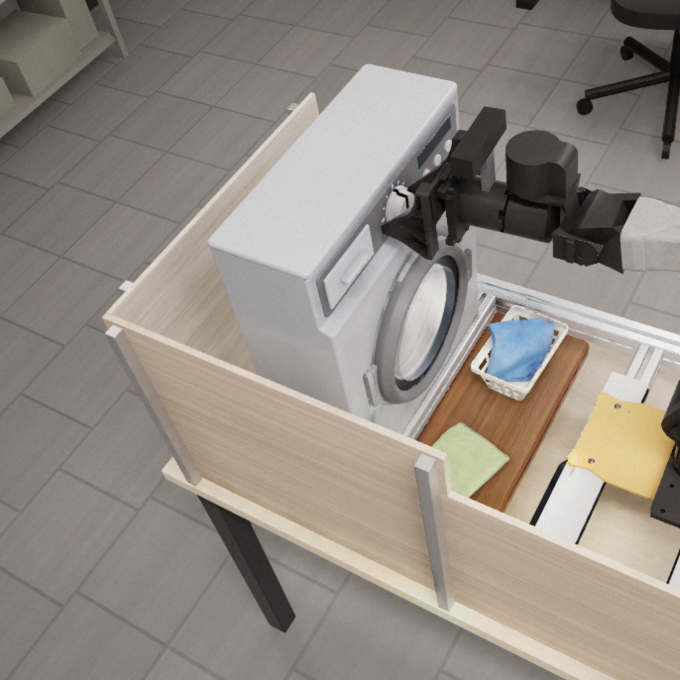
Question: How distant is pixel (59, 660) from the white basket at pixel (502, 386)?
A) 2.42 m B) 0.83 m C) 1.41 m D) 0.48 m
Answer: C) 1.41 m

Question: how far apart pixel (417, 586) and pixel (426, 467)
A) 0.41 m B) 1.12 m C) 0.68 m D) 0.25 m
Answer: A) 0.41 m

Question: In the actual world, the washing machine door at pixel (405, 340) is how far from the washing machine soap drawer at pixel (356, 258)?
A) 0.10 m B) 0.22 m C) 0.14 m D) 0.32 m
Answer: B) 0.22 m

